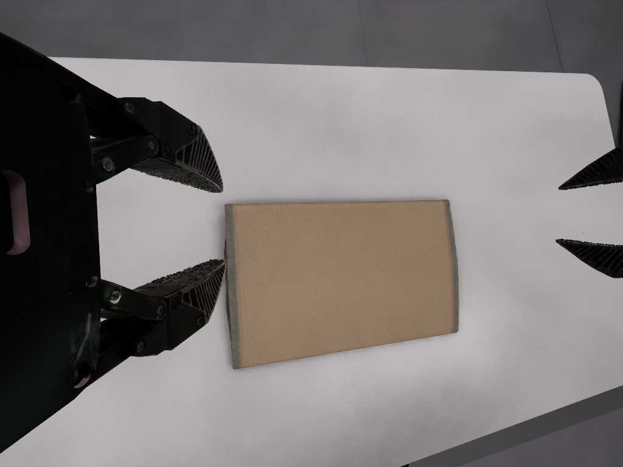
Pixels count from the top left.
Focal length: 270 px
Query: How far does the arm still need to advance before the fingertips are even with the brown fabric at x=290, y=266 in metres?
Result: 0.149 m
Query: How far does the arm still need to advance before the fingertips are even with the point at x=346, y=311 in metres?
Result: 0.173 m
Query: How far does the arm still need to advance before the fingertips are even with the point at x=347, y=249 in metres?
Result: 0.182 m
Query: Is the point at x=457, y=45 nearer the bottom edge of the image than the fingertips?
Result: no
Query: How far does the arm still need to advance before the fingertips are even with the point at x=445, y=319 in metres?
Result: 0.227 m
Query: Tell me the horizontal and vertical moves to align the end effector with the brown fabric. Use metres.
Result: 0.025 m right, then 0.056 m down
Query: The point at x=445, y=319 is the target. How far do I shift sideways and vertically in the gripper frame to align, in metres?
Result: 0.246 m right, then 0.146 m down
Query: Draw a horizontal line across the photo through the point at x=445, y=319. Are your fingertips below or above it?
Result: above
